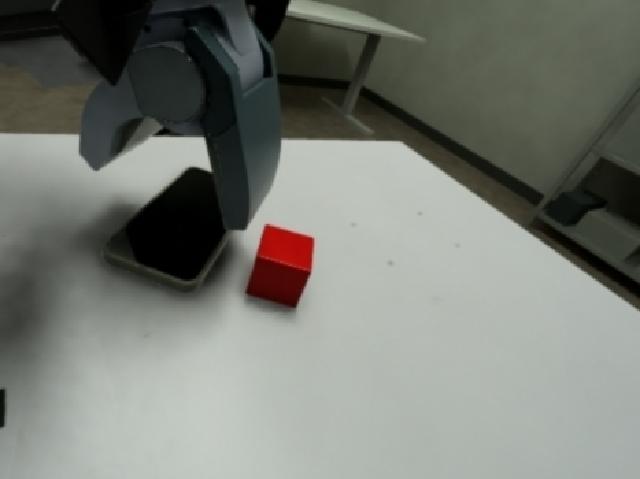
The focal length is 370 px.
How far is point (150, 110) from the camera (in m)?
0.211
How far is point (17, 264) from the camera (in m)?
0.250
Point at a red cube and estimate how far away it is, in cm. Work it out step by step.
Location: (288, 266)
Opposite edges: (272, 300), (292, 231)
Span in pixels = sqrt((292 - 272)^2 + (300 - 231)^2) = 72 px
Real span ≈ 5.4 cm
Depth = focal length * real span / span in pixels = 370 * 5.4 / 72 = 27.8 cm
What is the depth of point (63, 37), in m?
0.118
